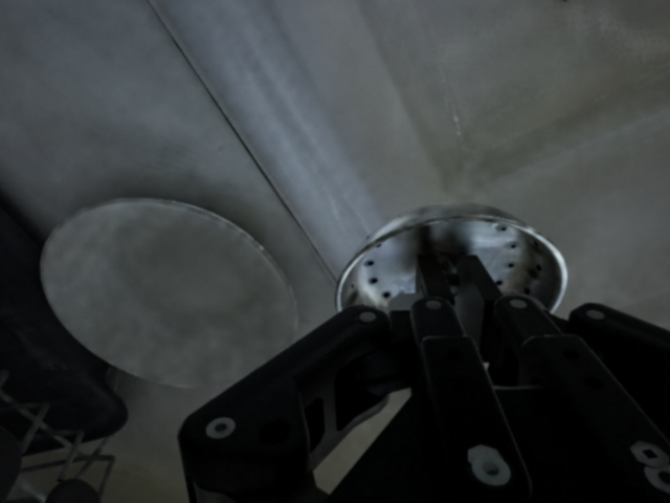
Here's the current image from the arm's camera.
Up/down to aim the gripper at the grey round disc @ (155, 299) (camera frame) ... down
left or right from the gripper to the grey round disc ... left
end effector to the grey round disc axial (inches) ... 4
